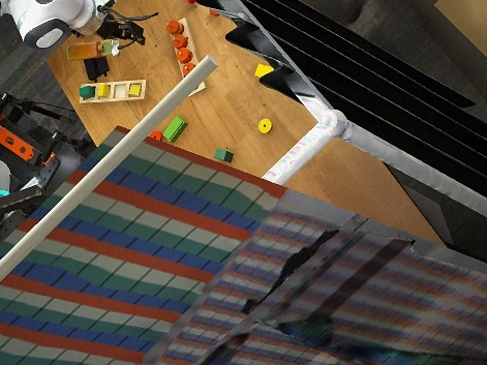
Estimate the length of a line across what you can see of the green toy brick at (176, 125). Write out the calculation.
Real size ≈ 6.6 cm
Opposite edges: (167, 139), (183, 118)
Apparent size = √((183 − 167)² + (139 − 118)²) = 26 px
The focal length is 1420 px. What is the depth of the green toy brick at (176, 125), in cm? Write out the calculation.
Depth = focal length × real size / apparent size = 1420 × 6.6 / 26 = 360.5 cm
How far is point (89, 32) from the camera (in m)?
3.382
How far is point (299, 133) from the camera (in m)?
3.448
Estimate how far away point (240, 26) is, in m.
2.362
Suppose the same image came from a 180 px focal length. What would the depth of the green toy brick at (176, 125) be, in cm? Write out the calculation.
Depth = focal length × real size / apparent size = 180 × 6.6 / 26 = 45.7 cm
